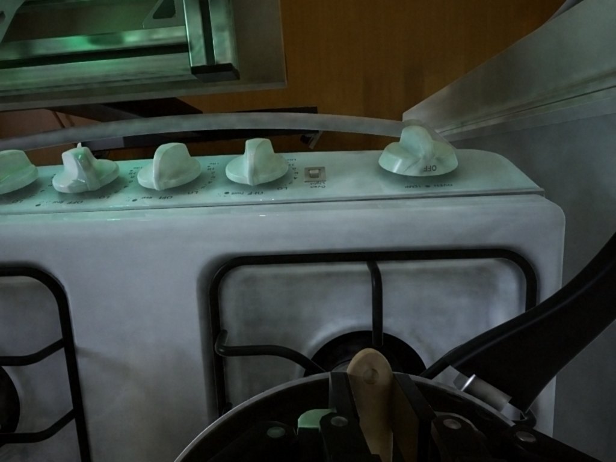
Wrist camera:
| nearest pick (the long grey bar at <155, 127>, the surface at <394, 285>) | The surface at <394, 285>. |
| nearest pick (the surface at <580, 134>, the stove grate at <252, 260>) | The stove grate at <252, 260>. |
| further back: the knob at <168, 163> or the surface at <260, 74> | The surface at <260, 74>. |
| the surface at <62, 233> distance from lens | 277 mm. |
| the surface at <81, 37>-to-surface at <452, 85> depth gap | 357 mm. |
| the surface at <352, 389> z distance from camera | 154 mm. |
